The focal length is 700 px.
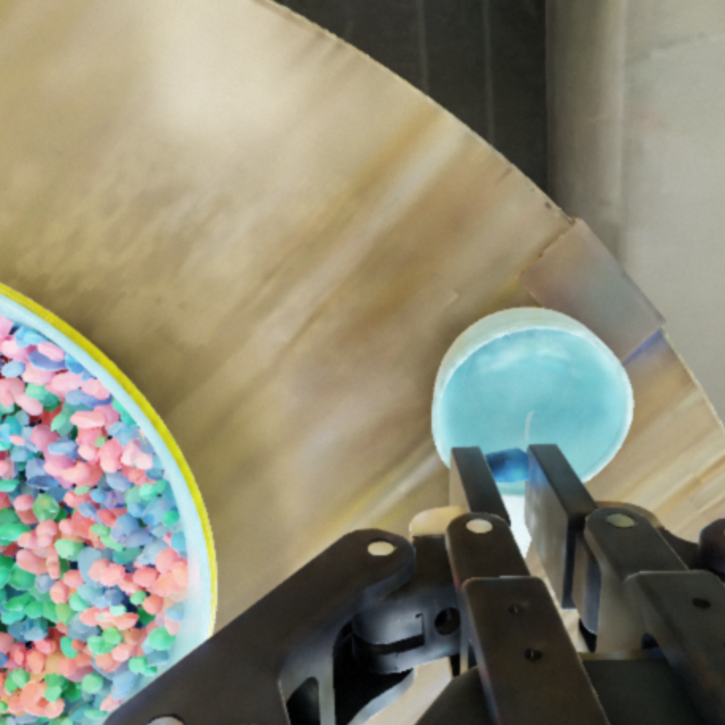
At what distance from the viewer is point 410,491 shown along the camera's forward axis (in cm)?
25.5

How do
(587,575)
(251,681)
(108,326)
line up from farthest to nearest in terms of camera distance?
1. (108,326)
2. (587,575)
3. (251,681)

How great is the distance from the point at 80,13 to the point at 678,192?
0.784 meters

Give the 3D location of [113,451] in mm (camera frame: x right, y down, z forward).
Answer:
(-71, 25, 200)

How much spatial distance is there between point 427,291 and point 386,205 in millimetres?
31

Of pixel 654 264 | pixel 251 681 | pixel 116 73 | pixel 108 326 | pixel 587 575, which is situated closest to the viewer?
pixel 251 681

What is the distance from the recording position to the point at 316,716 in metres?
0.102

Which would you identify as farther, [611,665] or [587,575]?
[587,575]

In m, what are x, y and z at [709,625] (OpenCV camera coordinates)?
(0.045, 0.034, 0.089)

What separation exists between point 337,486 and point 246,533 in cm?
3.8

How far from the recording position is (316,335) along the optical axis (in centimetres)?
23.7

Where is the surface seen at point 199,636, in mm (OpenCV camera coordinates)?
(-43, 73, 185)

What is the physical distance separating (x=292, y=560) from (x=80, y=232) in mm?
137

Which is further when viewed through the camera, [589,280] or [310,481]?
[310,481]

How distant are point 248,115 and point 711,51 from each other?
76.8 cm

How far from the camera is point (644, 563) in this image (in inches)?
4.32

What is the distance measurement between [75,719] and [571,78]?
3.365 ft

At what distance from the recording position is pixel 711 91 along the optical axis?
80.3 cm

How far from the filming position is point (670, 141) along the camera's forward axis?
2.689ft

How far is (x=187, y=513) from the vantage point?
175 millimetres

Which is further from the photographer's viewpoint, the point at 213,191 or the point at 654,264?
the point at 654,264

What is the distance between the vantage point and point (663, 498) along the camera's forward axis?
258 mm

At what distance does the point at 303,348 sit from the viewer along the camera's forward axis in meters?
0.238
